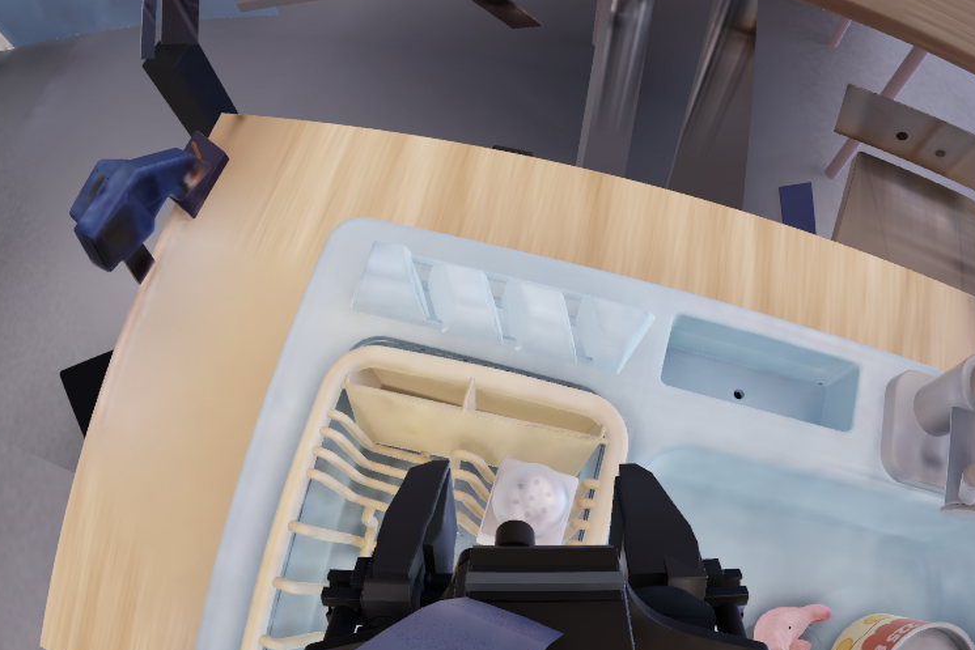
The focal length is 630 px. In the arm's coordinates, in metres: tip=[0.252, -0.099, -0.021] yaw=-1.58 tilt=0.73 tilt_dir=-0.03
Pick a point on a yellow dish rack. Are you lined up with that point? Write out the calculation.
Yellow dish rack: at (473, 424)
Spot straight below the gripper: (530, 506)
Offset right in the image ≈ -0.022 m
Offset up in the image ≈ 0.038 m
Image right, in the arm's axes = (cos(yaw), sin(yaw)) = (cos(-1.58), sin(-1.58)) = (-0.009, -1.000)
Image up, in the arm's axes = (-sin(yaw), cos(yaw)) = (1.000, -0.009)
Move = offset right · image right + offset up · image up = -0.022 · (-0.009, -1.000) + 0.038 · (1.000, -0.009) = (0.038, 0.022) m
Target = tip + move = (0.252, -0.099) + (0.038, 0.022) = (0.290, -0.077) m
Length of the move = √(0.038² + 0.022²) = 0.044 m
Lined up (within 0.02 m)? 0.044 ≥ 0.02, so no
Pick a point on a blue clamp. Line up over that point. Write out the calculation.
Blue clamp: at (126, 205)
Spot straight below the gripper: (530, 506)
Offset right in the image ≈ -0.232 m
Offset up in the image ≈ 0.171 m
Image right, in the arm's axes = (cos(yaw), sin(yaw)) = (cos(-1.58), sin(-1.58)) = (-0.009, -1.000)
Image up, in the arm's axes = (-sin(yaw), cos(yaw)) = (1.000, -0.009)
Move = offset right · image right + offset up · image up = -0.232 · (-0.009, -1.000) + 0.171 · (1.000, -0.009) = (0.173, 0.230) m
Target = tip + move = (0.252, -0.099) + (0.173, 0.230) = (0.425, 0.131) m
Length of the move = √(0.173² + 0.230²) = 0.288 m
Already lined up (within 0.02 m)? 0.288 ≥ 0.02, so no
